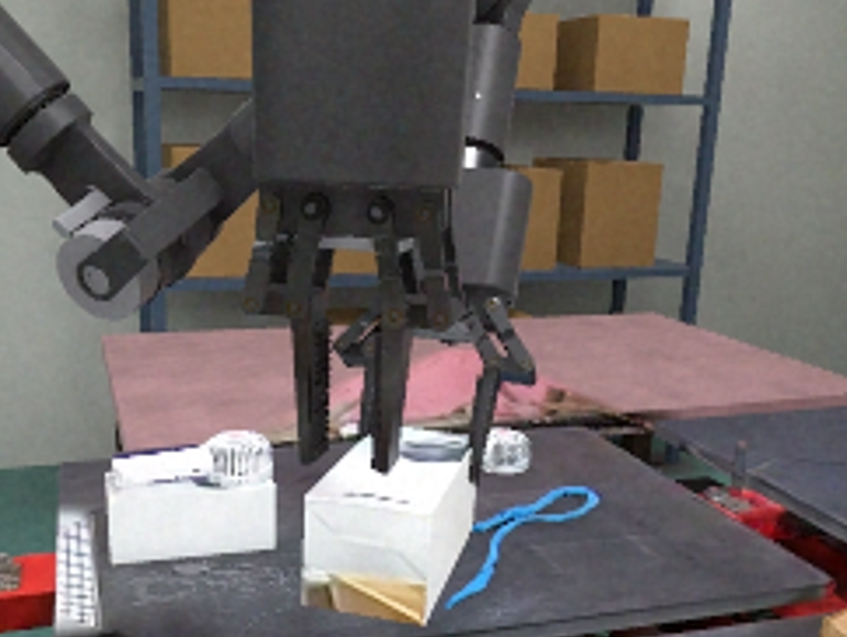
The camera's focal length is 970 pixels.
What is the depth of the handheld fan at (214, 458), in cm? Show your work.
Physical span ≈ 13.8 cm
Edge pixels: (112, 458), (273, 458)
Span in pixels = 273 − 112 = 161 px
Distance = focal length × physical span / span in pixels = 970 × 13.8 / 161 = 83.1 cm
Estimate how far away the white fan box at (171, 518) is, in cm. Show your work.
Physical span ≈ 14.3 cm
Edge pixels: (108, 518), (275, 518)
Span in pixels = 275 − 108 = 167 px
Distance = focal length × physical span / span in pixels = 970 × 14.3 / 167 = 83.1 cm
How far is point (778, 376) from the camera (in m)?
1.89
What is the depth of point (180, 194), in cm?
77.2
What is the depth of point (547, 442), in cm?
118.5
